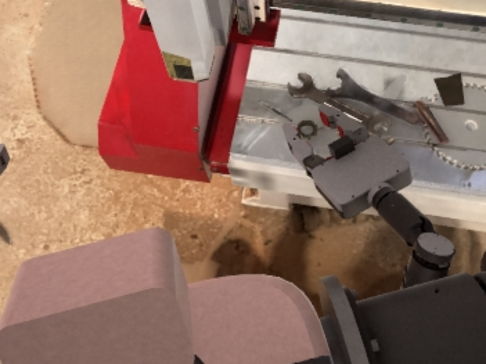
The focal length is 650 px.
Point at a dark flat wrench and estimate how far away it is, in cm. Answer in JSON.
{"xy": [357, 92], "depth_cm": 137.0}
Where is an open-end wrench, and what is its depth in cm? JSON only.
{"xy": [308, 83], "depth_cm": 137.5}
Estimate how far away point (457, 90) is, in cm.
136.6
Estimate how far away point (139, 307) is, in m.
0.378
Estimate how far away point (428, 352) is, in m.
0.601
